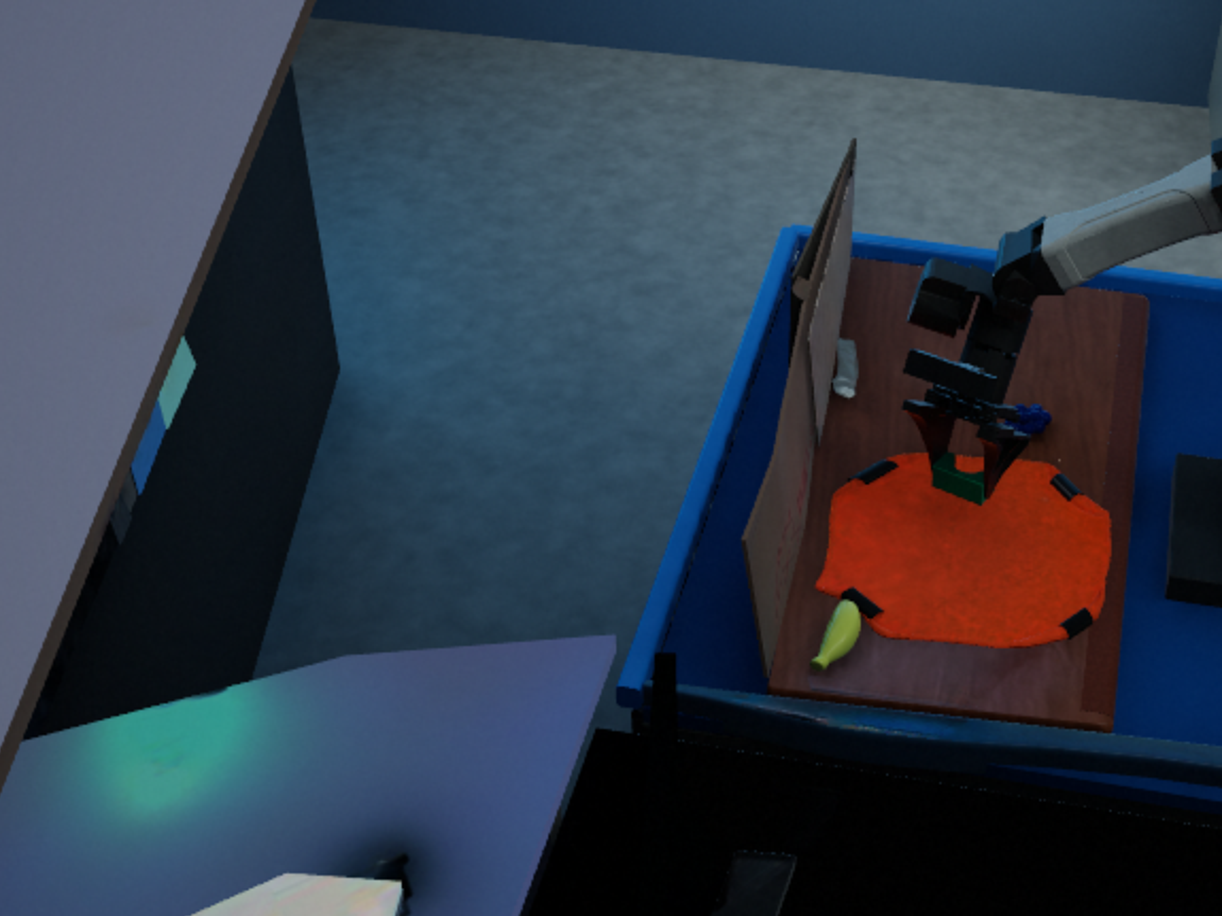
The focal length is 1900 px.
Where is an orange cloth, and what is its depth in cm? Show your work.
Pixel: (1033, 549)
Edge pixels: (828, 538), (1108, 562)
Apparent size = sqrt((1108 - 828)^2 + (562 - 538)^2) = 281 px
Real size ≈ 30.0 cm
Distance = focal length * real size / apparent size = 1900 * 30.0 / 281 = 202.8 cm
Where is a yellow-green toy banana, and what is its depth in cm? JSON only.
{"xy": [838, 628], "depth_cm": 189.9}
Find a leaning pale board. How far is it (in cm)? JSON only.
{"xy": [836, 285], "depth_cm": 226.4}
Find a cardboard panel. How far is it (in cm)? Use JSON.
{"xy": [783, 502], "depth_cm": 192.9}
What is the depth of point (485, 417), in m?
3.36
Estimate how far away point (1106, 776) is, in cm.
183.6
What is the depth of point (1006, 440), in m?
1.99
